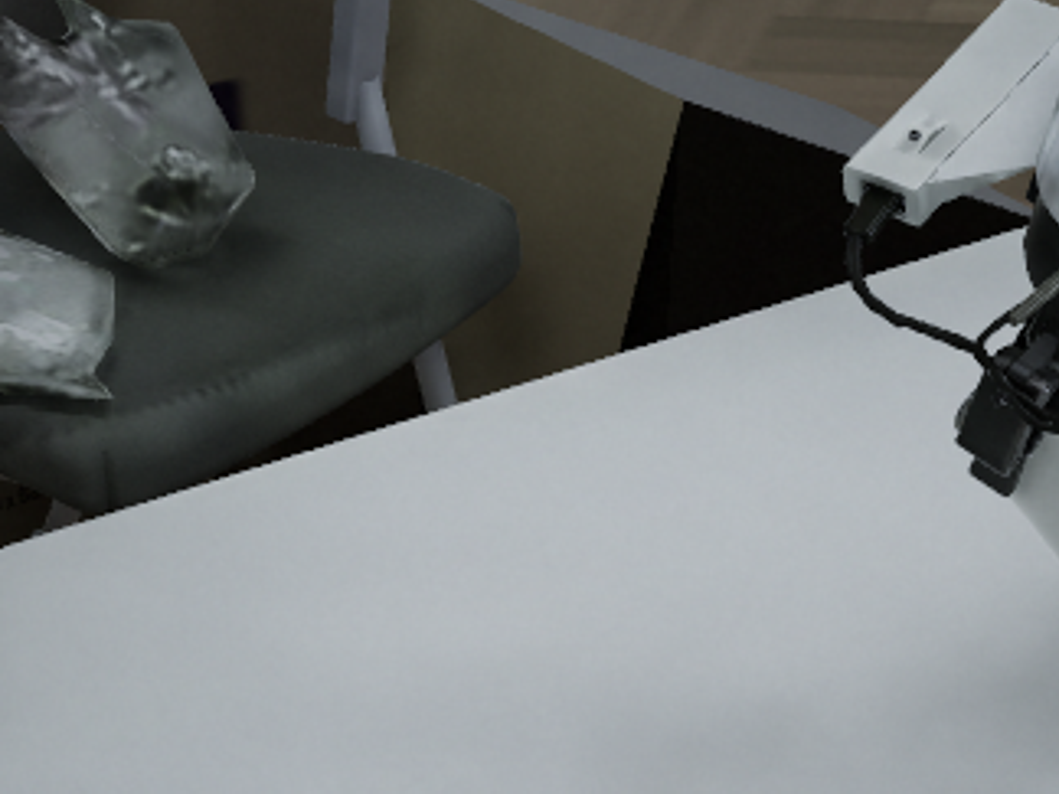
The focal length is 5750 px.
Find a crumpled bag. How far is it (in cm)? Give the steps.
Location: (112, 109)
Endpoints: (66, 33), (187, 260)
Apparent size = √((187 − 66)² + (260 − 33)²) = 257 px
Real size ≈ 17.5 cm
Distance from the camera = focal length × real size ÷ apparent size = 5750 × 17.5 ÷ 257 = 391.5 cm
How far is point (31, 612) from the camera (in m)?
2.757
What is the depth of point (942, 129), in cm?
240.9
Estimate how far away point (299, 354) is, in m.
3.766
